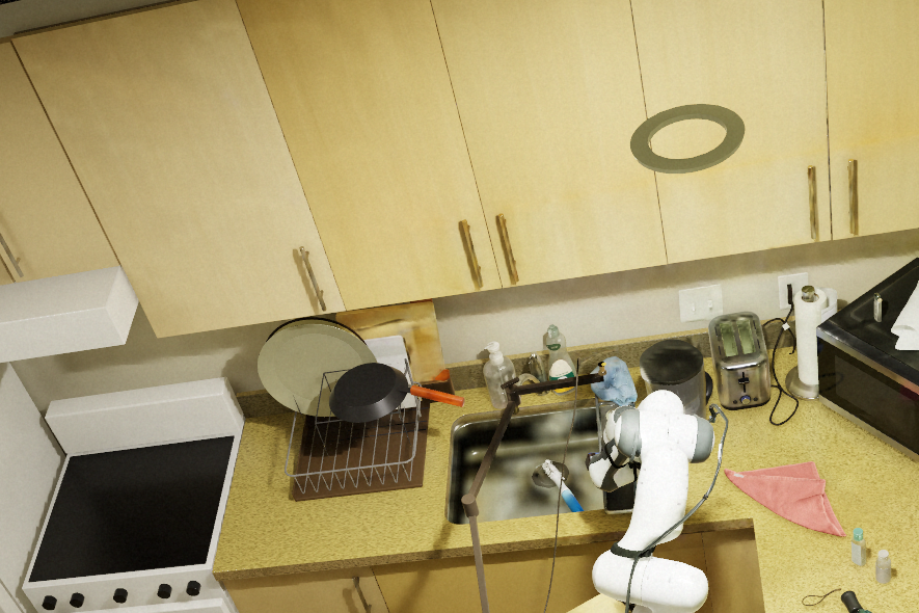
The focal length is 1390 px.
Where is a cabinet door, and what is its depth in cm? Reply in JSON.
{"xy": [339, 121], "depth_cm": 321.8}
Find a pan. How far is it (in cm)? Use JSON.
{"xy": [376, 382], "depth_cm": 381.2}
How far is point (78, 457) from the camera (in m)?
4.455
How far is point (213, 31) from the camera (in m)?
3.079
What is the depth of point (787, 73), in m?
3.035
